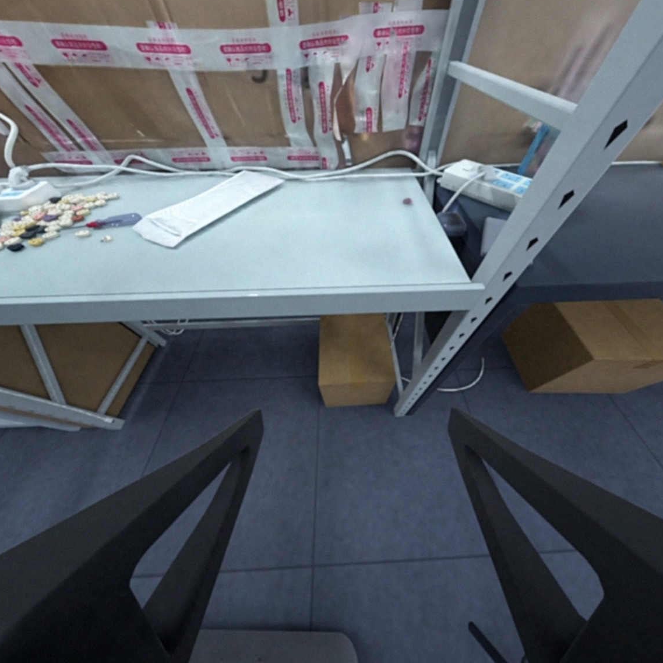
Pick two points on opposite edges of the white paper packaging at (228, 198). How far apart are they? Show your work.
True span ≈ 27.6 cm
Edge pixels: (144, 238), (275, 177)
Span in pixels = √((275 - 144)² + (238 - 177)²) = 145 px
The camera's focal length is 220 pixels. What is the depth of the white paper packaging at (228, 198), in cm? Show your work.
Depth = focal length · true span / span in pixels = 220 · 27.6 / 145 = 41.9 cm
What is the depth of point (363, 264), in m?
0.335
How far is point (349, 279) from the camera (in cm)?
31.5
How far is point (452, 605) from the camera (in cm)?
62.1
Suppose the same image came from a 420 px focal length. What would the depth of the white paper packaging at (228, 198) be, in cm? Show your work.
Depth = focal length · true span / span in pixels = 420 · 27.6 / 145 = 79.9 cm
